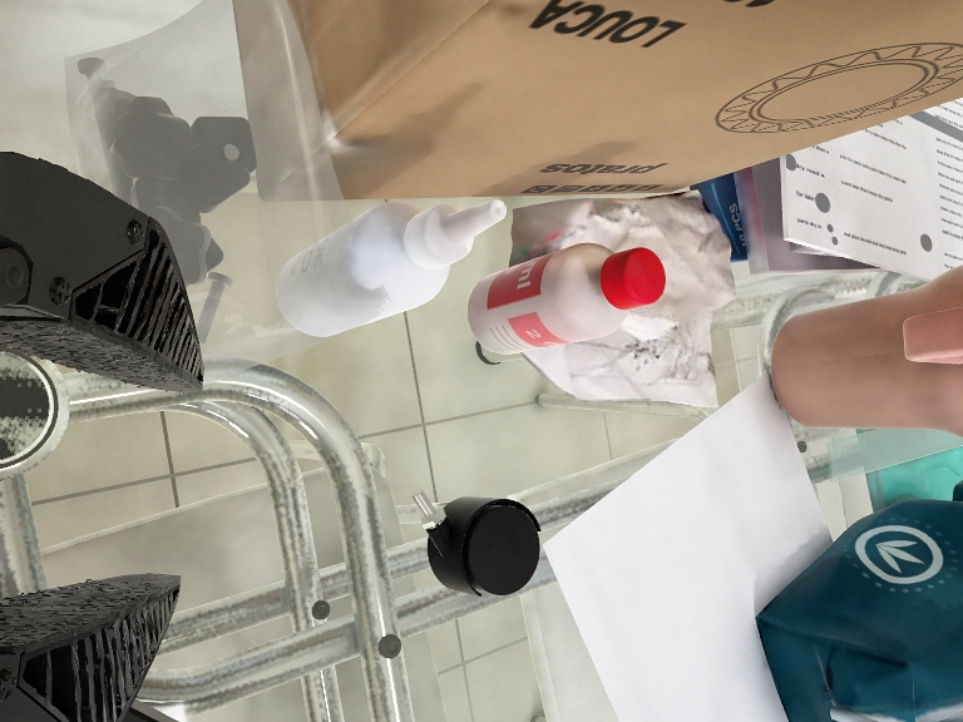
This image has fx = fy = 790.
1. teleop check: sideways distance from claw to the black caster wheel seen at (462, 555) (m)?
0.051 right
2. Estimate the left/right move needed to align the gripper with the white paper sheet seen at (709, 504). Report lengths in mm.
181 right
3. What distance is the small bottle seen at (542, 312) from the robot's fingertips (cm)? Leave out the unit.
18.5
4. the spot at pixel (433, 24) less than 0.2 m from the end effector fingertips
Yes
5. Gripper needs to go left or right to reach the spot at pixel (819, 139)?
right
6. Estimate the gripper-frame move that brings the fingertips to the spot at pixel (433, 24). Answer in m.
0.061 right, 0.121 up, 0.005 forward
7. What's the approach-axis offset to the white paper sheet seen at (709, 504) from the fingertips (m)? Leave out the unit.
0.301
